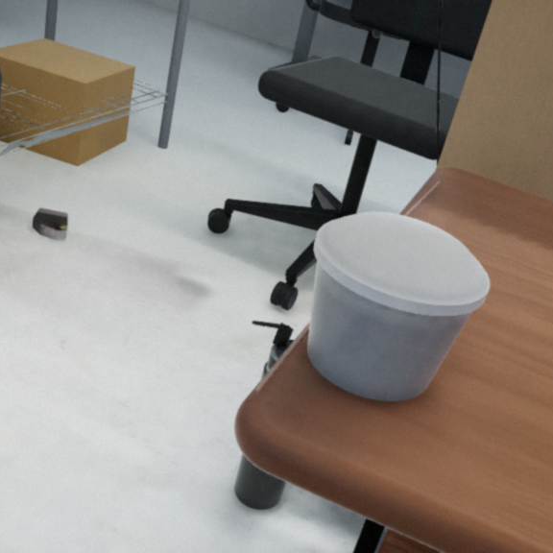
Prompt: I'm curious how wide the light grey container at pixel 428,282 is. I need it in cm. Return JSON.
Response: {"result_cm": 6.2}

Prompt: Depth check: which is nearer the camera, the chair at pixel 317,91 or the light grey container at pixel 428,282? Return JSON.
Response: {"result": "light grey container"}

Prompt: Please estimate how far the light grey container at pixel 428,282 lies from the chair at pixel 317,91. I need it in cm. Return JSON.
Response: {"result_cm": 138.1}

